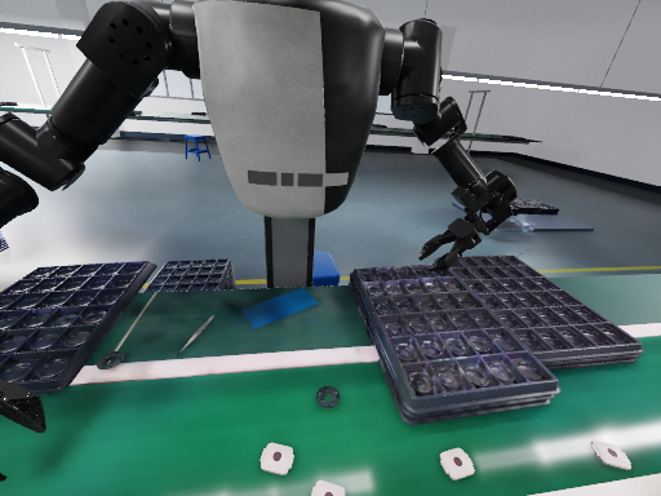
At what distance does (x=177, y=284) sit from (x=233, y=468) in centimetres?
94.4

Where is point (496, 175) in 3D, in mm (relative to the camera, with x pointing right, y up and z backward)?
(485, 213, -807)

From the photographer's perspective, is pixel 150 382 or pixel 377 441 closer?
pixel 377 441

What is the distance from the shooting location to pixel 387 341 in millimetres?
590

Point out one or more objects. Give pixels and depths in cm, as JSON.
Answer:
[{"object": "blue rectangular sheet", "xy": [270, 309], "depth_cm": 73.4}, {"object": "black parts tray", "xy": [35, 317], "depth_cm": 64.6}, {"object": "white conveyor rail", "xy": [275, 359], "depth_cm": 59.6}]

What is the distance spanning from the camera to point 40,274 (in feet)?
2.61

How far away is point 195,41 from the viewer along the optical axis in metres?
0.41

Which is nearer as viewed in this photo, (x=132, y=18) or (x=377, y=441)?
(x=132, y=18)

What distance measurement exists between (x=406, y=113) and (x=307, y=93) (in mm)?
220

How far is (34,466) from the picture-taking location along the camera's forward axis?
40.5 cm

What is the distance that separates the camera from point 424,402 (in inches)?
18.87

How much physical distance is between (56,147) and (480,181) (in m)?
0.98

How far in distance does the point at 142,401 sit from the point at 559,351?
0.86m

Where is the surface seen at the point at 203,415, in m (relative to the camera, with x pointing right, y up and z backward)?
(-0.224, -0.295, -0.487)

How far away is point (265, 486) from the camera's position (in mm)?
405

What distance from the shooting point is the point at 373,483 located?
41.7 centimetres

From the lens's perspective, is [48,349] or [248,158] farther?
[48,349]

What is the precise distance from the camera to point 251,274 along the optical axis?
2.14m
